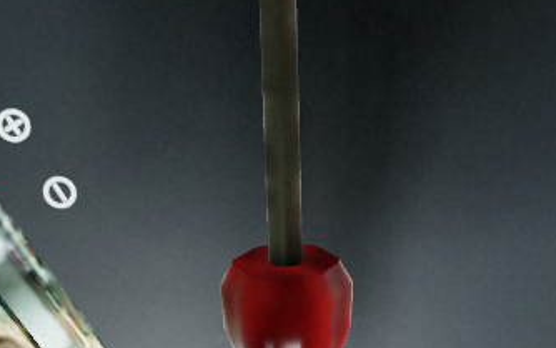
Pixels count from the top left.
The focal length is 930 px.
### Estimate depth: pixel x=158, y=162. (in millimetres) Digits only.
116

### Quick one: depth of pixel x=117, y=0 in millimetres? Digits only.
111

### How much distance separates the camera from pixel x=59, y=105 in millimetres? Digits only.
115

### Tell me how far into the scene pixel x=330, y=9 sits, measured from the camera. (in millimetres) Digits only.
110

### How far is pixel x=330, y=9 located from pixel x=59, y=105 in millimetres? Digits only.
35

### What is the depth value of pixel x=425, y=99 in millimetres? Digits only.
113

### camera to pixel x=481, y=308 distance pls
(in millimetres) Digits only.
120

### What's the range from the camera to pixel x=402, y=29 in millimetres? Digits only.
111

